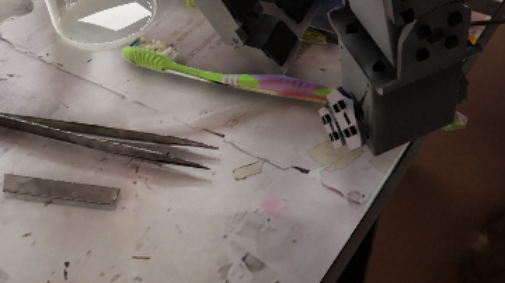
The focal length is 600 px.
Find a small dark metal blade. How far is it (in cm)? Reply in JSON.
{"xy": [45, 189], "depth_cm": 29.3}
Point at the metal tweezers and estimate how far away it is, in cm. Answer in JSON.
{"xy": [45, 125], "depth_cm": 32.1}
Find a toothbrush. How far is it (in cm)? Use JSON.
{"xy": [284, 84], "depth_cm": 32.4}
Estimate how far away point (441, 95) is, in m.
0.20
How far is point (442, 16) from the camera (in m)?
0.16
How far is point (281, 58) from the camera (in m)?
0.33
